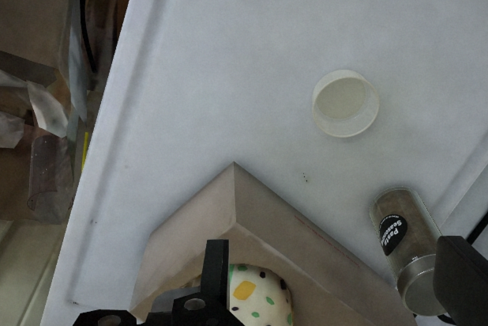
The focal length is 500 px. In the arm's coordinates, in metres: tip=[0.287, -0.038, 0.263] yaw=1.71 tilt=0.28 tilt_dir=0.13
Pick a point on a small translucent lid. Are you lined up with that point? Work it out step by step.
Small translucent lid: pixel (350, 99)
Where the gripper would land: (282, 59)
Gap right in the image ≈ 0.049 m
Gap up in the image ≈ -0.029 m
Image right, in the arm's axes = (cos(yaw), sin(yaw)) = (cos(1.71), sin(1.71)) = (-0.139, 0.990)
Image up, in the arm's axes = (-sin(yaw), cos(yaw)) = (-0.990, -0.139)
Move = gap right · image right + gap up · image up = 0.049 · (-0.139, 0.990) + (-0.029) · (-0.990, -0.139) = (0.022, 0.053) m
Goal = tip + move = (0.287, -0.038) + (0.022, 0.053) = (0.309, 0.015) m
Length of the move = √(0.022² + 0.053²) = 0.057 m
Lined up (within 0.02 m)? 0.057 ≥ 0.02, so no
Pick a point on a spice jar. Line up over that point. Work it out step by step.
Spice jar: pixel (398, 210)
Where the gripper would land: (282, 59)
Gap right in the image ≈ 0.086 m
Gap up in the image ≈ -0.104 m
Image right, in the arm's axes = (cos(yaw), sin(yaw)) = (cos(1.71), sin(1.71)) = (-0.139, 0.990)
Image up, in the arm's axes = (-sin(yaw), cos(yaw)) = (-0.990, -0.139)
Move = gap right · image right + gap up · image up = 0.086 · (-0.139, 0.990) + (-0.104) · (-0.990, -0.139) = (0.091, 0.100) m
Goal = tip + move = (0.287, -0.038) + (0.091, 0.100) = (0.378, 0.062) m
Length of the move = √(0.091² + 0.100²) = 0.135 m
Lined up before the move (within 0.02 m)? 0.135 ≥ 0.02, so no
